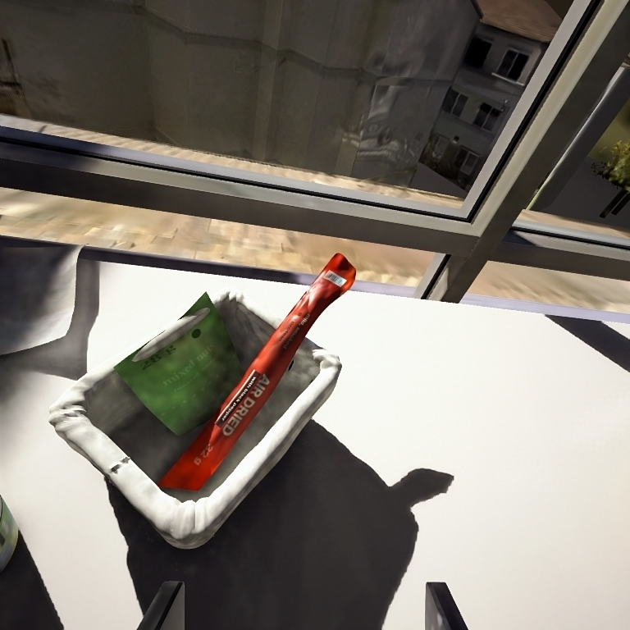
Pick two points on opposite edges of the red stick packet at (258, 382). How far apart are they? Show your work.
Real size ≈ 25.1 cm
Edge pixels: (178, 488), (350, 263)
Size in pixels = √((350 - 178)² + (488 - 263)²) = 283 px
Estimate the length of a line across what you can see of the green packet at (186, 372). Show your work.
Real size ≈ 9.4 cm
Edge pixels: (146, 406), (230, 337)
Size in pixels = √((230 - 146)² + (406 - 337)²) = 109 px
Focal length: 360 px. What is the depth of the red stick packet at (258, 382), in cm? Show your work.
Depth = focal length · real size / size in pixels = 360 · 25.1 / 283 = 31.9 cm
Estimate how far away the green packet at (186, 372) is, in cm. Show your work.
Depth = focal length · real size / size in pixels = 360 · 9.4 / 109 = 31.0 cm
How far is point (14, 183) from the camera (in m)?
0.511
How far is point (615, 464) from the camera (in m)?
0.419
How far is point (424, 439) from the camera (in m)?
0.387
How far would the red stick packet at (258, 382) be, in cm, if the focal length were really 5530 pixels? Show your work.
Depth = focal length · real size / size in pixels = 5530 · 25.1 / 283 = 490.5 cm
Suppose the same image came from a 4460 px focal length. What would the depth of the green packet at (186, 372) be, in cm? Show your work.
Depth = focal length · real size / size in pixels = 4460 · 9.4 / 109 = 384.6 cm
